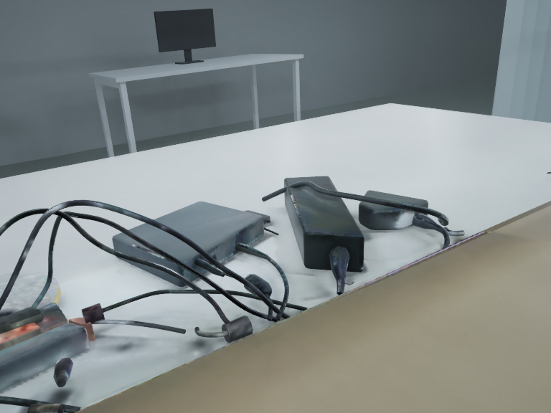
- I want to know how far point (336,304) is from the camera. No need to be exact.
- 0.42m
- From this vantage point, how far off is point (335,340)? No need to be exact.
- 0.37m
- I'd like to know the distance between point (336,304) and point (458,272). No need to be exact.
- 0.14m
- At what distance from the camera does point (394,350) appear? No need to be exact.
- 0.36m
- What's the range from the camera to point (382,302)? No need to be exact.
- 0.42m
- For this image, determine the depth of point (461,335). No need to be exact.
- 0.37m
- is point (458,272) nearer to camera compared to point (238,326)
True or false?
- false
